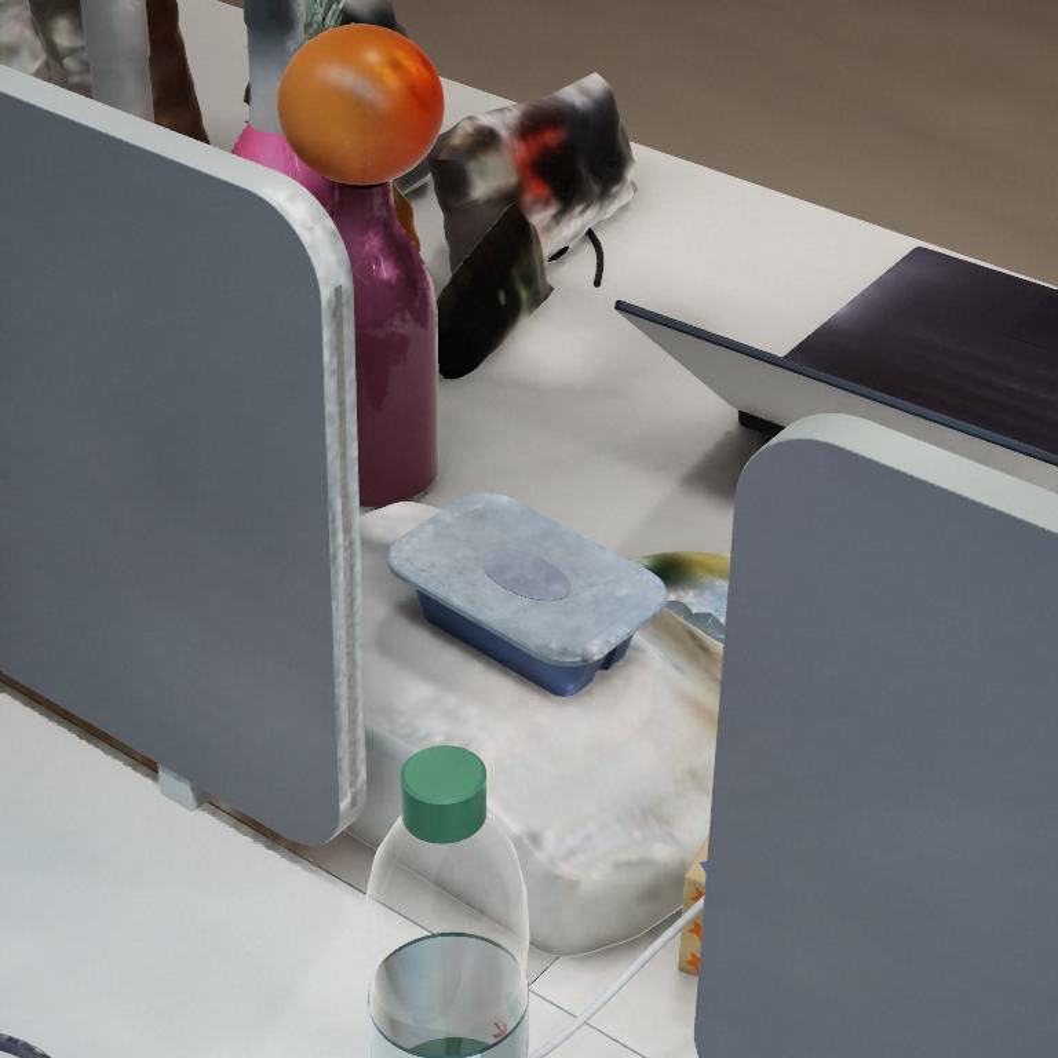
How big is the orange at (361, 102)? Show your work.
Real size ~ 8.2 cm
Opposite edges: (303, 162), (418, 46)
Size in the image = sqrt((418 - 303)**2 + (162 - 46)**2) = 163 px
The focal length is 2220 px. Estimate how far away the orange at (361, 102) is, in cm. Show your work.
Distance from the camera = focal length * real size / size in the image = 2220 * 8.2 / 163 = 111.7 cm
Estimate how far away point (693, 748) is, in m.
1.01
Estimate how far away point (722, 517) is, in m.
1.24
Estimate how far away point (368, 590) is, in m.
1.05
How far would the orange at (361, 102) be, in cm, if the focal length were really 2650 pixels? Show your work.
Distance from the camera = focal length * real size / size in the image = 2650 * 8.2 / 163 = 133.3 cm
